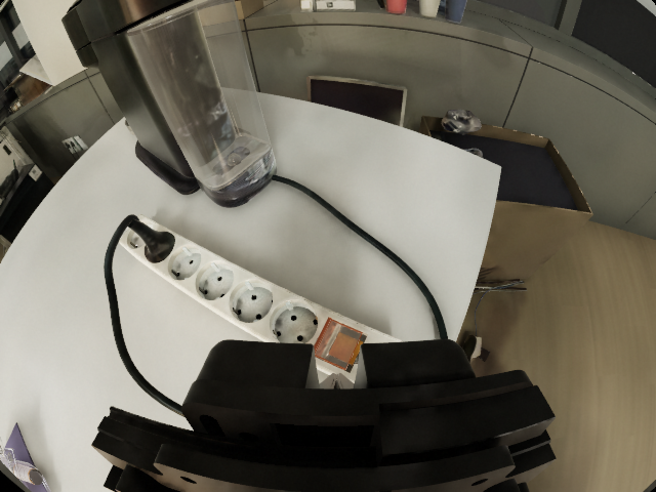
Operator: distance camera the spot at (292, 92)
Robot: approximately 97.9 centimetres
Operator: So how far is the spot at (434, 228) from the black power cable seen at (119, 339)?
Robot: approximately 31.7 centimetres
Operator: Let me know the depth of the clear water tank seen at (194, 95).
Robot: approximately 20.2 centimetres
